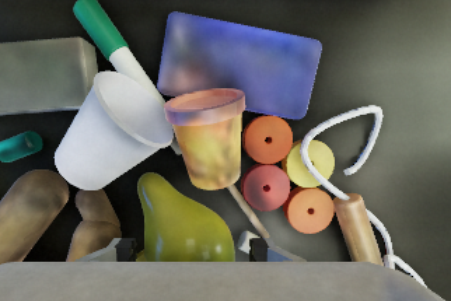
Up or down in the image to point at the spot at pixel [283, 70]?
up
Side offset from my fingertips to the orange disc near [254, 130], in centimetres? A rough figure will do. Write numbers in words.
right: four centimetres
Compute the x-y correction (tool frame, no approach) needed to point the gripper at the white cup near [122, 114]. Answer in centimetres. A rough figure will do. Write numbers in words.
left: five centimetres / up: nine centimetres
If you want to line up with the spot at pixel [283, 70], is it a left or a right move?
right
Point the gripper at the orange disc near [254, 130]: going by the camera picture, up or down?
up
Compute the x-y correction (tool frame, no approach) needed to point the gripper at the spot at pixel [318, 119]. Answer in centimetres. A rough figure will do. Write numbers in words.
right: ten centimetres / up: nine centimetres
